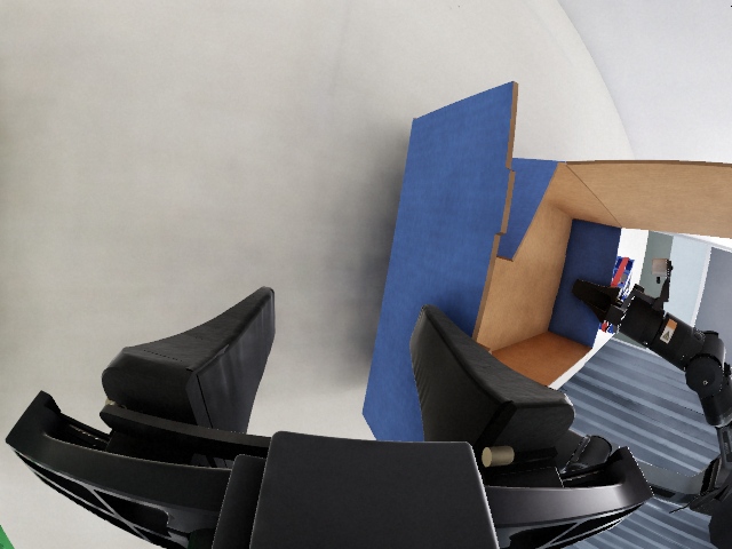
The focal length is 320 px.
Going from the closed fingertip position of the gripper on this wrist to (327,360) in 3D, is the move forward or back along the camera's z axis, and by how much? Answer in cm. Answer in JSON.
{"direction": "forward", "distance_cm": 7.7}

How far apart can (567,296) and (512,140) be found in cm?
41.8

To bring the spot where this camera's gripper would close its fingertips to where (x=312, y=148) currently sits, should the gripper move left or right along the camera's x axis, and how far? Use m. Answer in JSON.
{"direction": "left", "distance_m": 0.021}

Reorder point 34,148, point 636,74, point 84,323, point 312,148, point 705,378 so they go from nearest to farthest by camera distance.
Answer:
point 34,148 < point 84,323 < point 312,148 < point 705,378 < point 636,74

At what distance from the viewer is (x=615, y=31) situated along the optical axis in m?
0.298

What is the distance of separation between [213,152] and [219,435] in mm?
128

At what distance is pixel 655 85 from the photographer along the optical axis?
0.373 meters

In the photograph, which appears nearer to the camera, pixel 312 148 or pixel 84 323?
pixel 84 323

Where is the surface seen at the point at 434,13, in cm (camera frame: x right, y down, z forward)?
(5.1, -19.5, 18.1)

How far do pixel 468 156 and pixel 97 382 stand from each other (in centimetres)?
20.0

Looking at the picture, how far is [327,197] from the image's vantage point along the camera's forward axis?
0.174 meters

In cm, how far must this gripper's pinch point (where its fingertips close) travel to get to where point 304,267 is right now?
6.1

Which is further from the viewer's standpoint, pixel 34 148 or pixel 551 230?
pixel 551 230

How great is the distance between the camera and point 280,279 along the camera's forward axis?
0.554 feet

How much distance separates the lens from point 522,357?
1.064 ft

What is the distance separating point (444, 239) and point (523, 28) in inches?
12.59

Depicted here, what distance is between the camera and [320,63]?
0.149m

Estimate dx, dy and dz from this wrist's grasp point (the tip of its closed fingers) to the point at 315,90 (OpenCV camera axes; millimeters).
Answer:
(-20, -113, 27)

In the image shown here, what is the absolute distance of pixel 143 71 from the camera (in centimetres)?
9.9

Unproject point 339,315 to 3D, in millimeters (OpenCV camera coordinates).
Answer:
(-17, 25, 198)

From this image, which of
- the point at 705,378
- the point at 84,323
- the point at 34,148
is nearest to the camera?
the point at 34,148

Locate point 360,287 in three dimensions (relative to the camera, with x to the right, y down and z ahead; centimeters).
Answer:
(-0.3, 0.8, 20.3)

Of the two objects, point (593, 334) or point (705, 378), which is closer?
point (705, 378)

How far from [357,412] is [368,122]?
202 mm

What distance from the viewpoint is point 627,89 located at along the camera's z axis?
1.457ft

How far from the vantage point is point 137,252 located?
0.396ft

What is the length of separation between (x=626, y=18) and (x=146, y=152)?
0.606m
